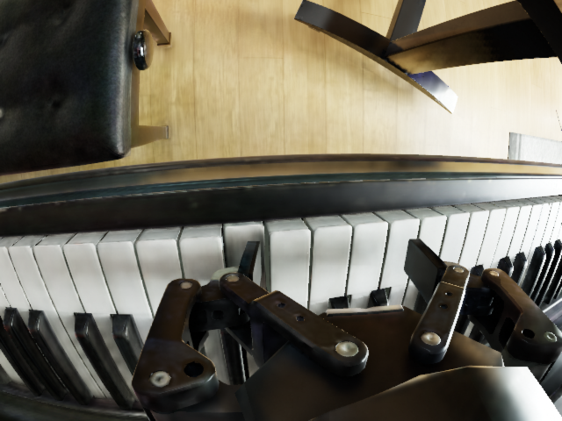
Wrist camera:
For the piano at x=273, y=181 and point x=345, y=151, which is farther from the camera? Point x=345, y=151 is the farther one.
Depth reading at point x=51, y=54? The depth is 27.7 cm.
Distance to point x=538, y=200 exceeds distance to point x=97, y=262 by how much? Around 7.1 cm, I think.
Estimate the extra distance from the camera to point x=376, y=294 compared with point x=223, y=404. Roughly 10.9 cm farther from the camera.
